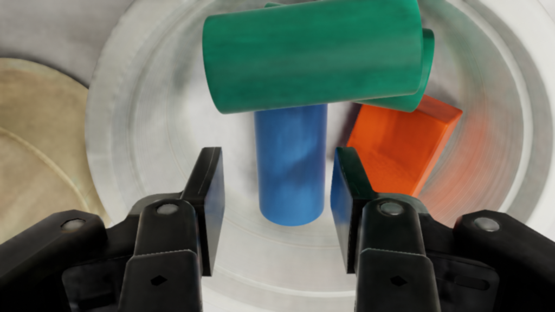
Operator: The blue block at column 280, row 153 from the green block at column 259, row 54, distance?
Robot: 5.8 centimeters
Operator: What depth does the camera see the green block at column 259, row 54 at?
Robot: 12.0 centimeters
Operator: What's the camera's distance to the blue block at column 280, row 153?
Robot: 17.1 centimeters
Operator: Check: point column 154, row 114 nearer than 20 centimeters to camera?
Robot: yes
Operator: Identify the one closer to the camera: point column 393, row 220 or point column 515, row 39.
Robot: point column 393, row 220
Operator: How far away does point column 365, row 144 sit from the point where this was shot?
Robot: 17.8 centimeters
